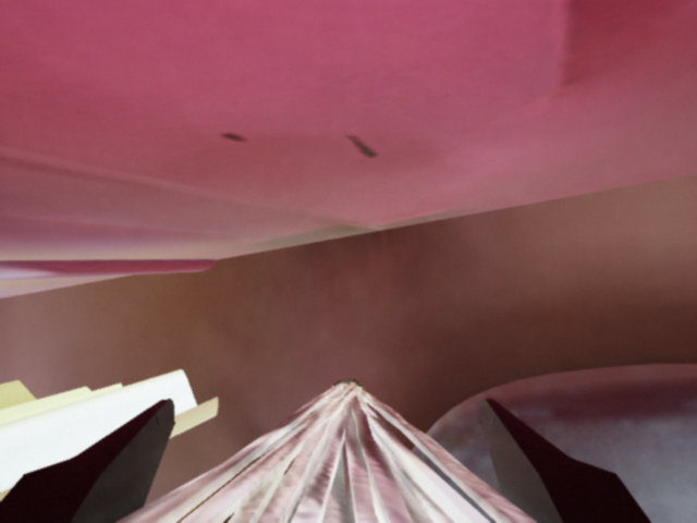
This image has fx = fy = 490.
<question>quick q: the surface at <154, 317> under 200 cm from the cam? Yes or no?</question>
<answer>yes</answer>
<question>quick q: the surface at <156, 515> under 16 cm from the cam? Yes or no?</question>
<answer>yes</answer>
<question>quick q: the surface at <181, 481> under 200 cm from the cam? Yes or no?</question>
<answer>yes</answer>
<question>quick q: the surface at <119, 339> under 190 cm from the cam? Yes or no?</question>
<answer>yes</answer>
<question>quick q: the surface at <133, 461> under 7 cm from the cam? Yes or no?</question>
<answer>no</answer>
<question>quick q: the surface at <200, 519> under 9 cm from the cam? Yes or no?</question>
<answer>yes</answer>
